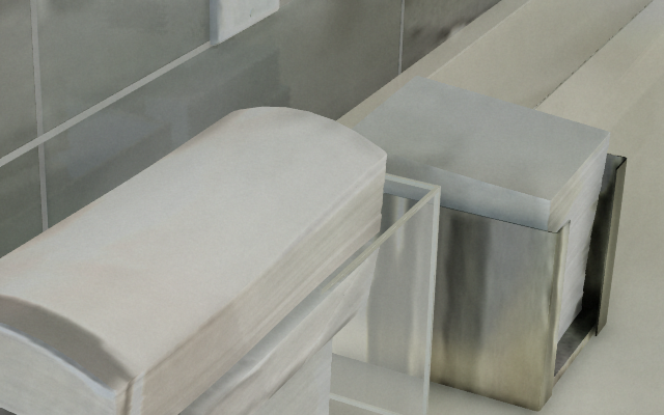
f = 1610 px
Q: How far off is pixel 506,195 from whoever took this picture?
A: 86.8 centimeters
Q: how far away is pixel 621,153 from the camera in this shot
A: 124.2 centimeters
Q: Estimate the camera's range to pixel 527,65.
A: 127.7 centimeters
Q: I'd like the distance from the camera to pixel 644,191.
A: 117.9 centimeters
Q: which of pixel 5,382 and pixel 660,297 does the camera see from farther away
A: pixel 660,297
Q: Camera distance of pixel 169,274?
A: 61.7 centimeters
